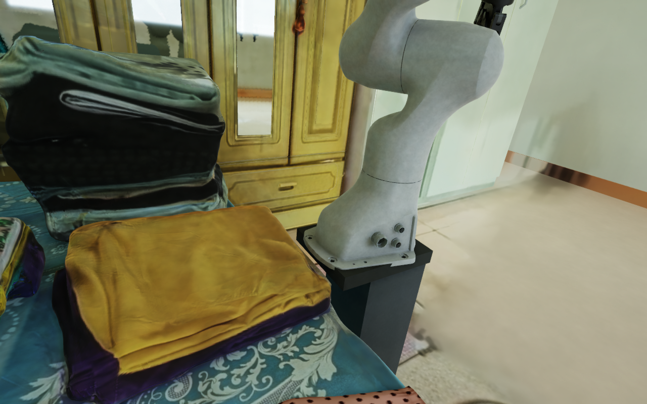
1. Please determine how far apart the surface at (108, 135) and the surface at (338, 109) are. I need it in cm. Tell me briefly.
It comes to 100.4 centimeters.
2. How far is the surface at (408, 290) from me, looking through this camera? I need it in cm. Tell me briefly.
About 68.0 centimeters.
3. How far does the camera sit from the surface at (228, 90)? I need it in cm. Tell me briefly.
Depth: 115.8 centimeters.
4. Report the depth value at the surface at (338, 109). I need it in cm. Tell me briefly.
Maybe 143.5 centimeters.
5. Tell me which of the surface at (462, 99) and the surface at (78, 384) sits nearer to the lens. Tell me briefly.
The surface at (78, 384), it seems.
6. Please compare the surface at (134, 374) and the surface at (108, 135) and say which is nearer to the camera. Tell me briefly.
Should be the surface at (134, 374).
